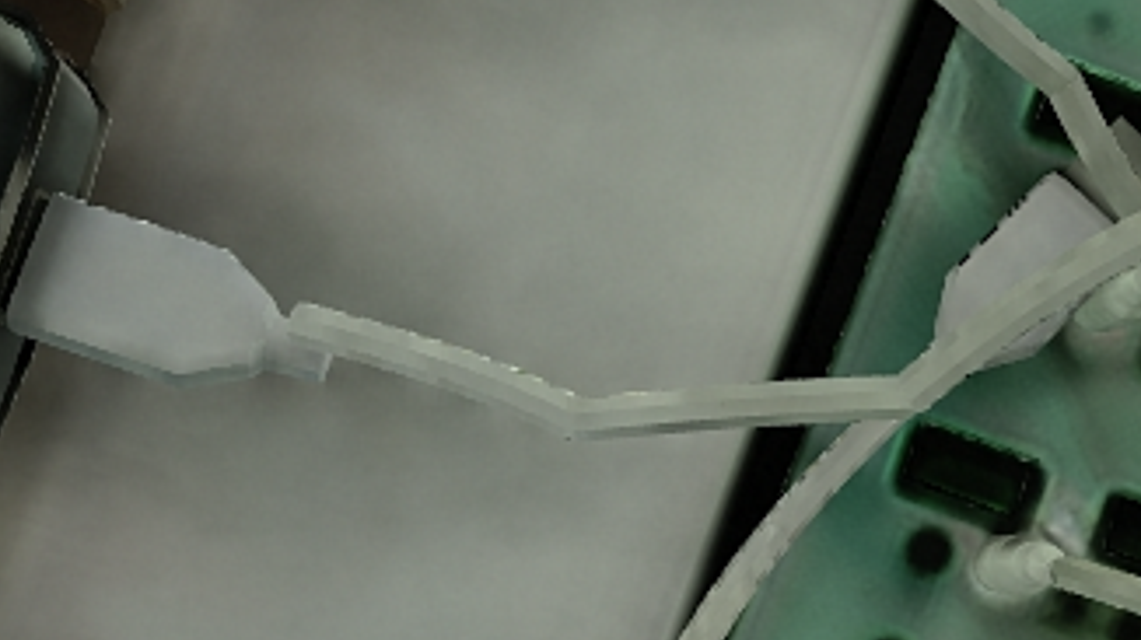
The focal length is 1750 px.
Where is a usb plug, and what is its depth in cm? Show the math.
Pixel: (155, 281)
Edge pixels: (149, 377), (195, 238)
Size in pixels = sqrt((195 - 149)**2 + (377 - 238)**2) = 146 px
Actual size ~ 1.5 cm
Depth = focal length * actual size / size in pixels = 1750 * 1.5 / 146 = 18.0 cm
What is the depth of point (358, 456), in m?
0.223
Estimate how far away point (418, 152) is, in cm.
22.3
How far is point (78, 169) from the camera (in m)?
0.186
